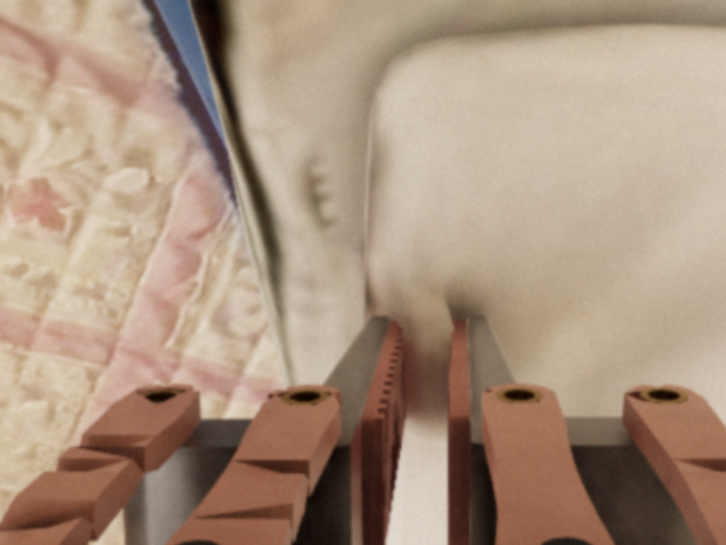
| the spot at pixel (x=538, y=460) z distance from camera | 96mm. |
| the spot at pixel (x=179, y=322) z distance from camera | 428mm. |
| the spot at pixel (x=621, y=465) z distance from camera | 112mm. |
